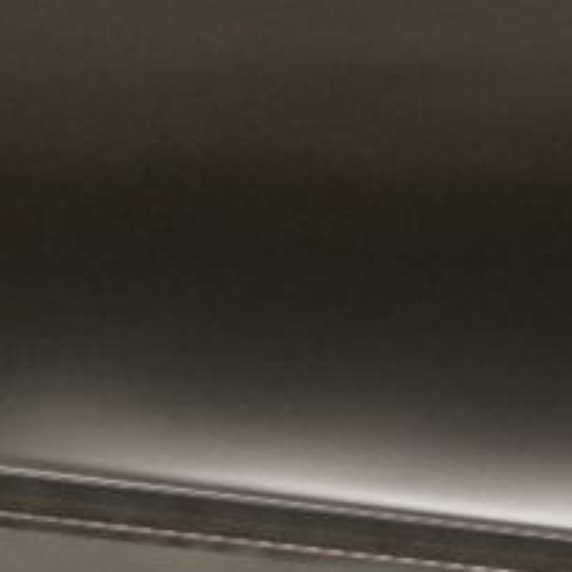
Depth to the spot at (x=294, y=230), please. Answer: Looks like 100.0 cm.
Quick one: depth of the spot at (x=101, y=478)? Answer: Looks like 98.8 cm.
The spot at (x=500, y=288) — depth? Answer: 99.2 cm.
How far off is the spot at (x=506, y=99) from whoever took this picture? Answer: I'd estimate 101.5 cm.
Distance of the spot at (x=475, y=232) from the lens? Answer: Estimated at 99.8 cm.
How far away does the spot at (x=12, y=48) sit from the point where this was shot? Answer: Depth: 102.5 cm.
